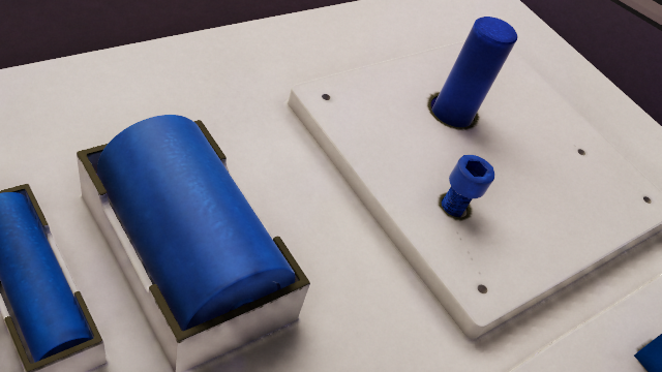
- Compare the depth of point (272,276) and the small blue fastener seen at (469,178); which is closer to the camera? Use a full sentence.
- In this photo, of point (272,276) and the small blue fastener seen at (469,178), the one closer to the camera is point (272,276).
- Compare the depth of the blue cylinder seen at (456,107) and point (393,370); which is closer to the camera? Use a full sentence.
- In this photo, of the blue cylinder seen at (456,107) and point (393,370), the one closer to the camera is point (393,370).
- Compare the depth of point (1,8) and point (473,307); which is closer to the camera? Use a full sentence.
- In this photo, of point (1,8) and point (473,307), the one closer to the camera is point (473,307).
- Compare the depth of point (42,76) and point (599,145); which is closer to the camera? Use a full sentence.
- In this photo, of point (42,76) and point (599,145), the one closer to the camera is point (42,76).
